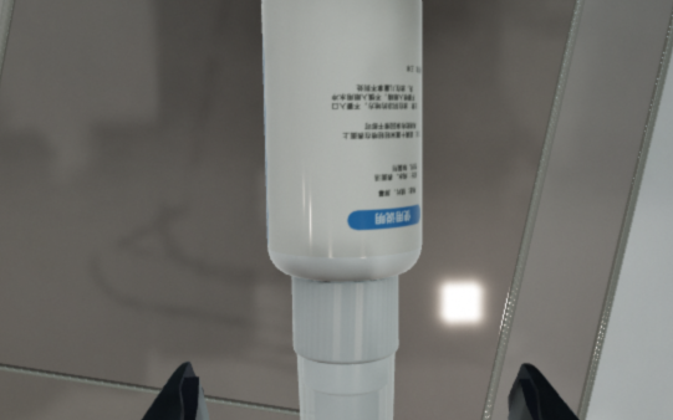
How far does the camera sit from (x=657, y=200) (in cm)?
23.9

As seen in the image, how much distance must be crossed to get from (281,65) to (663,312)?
0.534 ft

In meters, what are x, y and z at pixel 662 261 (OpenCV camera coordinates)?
(0.100, 0.016, 0.241)

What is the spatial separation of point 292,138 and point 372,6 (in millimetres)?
26

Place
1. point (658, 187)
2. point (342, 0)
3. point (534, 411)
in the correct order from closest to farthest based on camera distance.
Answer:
point (534, 411), point (342, 0), point (658, 187)

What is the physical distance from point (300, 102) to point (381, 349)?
4.8 cm

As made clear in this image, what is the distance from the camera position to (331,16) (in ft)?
0.435

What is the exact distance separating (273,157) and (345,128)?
16 mm

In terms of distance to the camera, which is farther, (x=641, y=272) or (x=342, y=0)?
(x=641, y=272)

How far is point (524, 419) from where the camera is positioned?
9.4 cm

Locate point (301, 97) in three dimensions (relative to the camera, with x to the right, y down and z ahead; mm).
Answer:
(-6, -19, 136)

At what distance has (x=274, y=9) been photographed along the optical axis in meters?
0.138

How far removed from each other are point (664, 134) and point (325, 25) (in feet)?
0.476

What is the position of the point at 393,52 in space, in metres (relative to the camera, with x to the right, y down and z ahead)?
(0.010, -0.027, 0.136)

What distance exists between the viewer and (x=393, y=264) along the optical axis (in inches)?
5.53

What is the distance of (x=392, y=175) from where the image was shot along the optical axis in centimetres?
13.8

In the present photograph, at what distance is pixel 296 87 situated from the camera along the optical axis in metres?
0.136

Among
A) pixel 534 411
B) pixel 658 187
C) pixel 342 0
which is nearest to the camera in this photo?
pixel 534 411

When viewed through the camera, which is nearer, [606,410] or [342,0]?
[342,0]

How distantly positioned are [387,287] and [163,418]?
0.063m

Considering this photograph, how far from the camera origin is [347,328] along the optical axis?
0.143 metres

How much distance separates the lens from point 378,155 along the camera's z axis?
13.6 cm

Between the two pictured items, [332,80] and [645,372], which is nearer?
[332,80]
